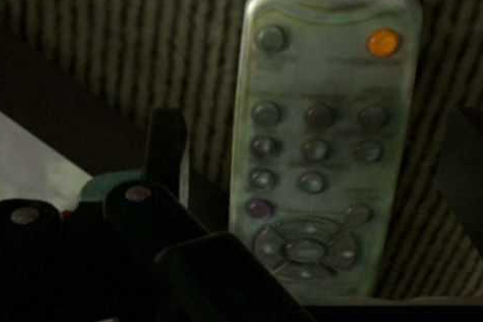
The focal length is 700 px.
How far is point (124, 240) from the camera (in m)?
0.112
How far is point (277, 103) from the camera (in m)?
0.184
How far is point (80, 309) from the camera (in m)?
0.120
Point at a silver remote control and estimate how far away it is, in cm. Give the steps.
Pixel: (300, 175)
Edge pixels: (234, 125), (404, 143)
Span in pixels = √((404 − 234)² + (143 − 125)²) = 171 px
Actual span ≈ 4.6 cm
Distance = focal length × actual span ÷ span in pixels = 700 × 4.6 ÷ 171 = 18.8 cm
